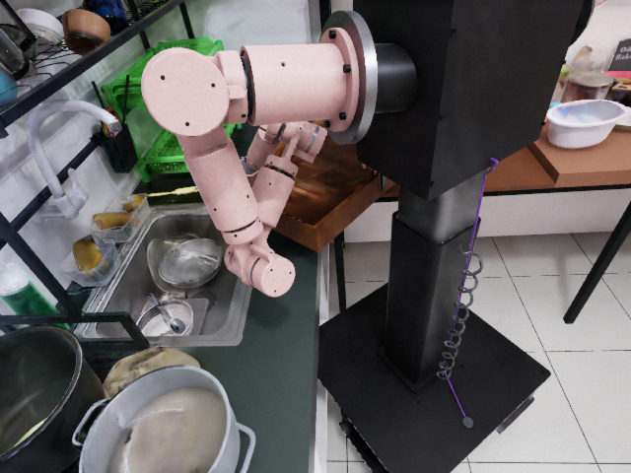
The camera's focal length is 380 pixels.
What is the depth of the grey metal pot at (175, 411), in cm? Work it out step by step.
Actual size ≈ 24.3 cm
Edges: (82, 418), (235, 418)
Apparent size = 235 − 82 = 153 px
Distance from the camera = focal length × actual size / apparent size = 380 × 24.3 / 153 = 60.4 cm
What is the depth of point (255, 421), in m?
0.656
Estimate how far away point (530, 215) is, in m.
1.910
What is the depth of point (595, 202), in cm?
184.3
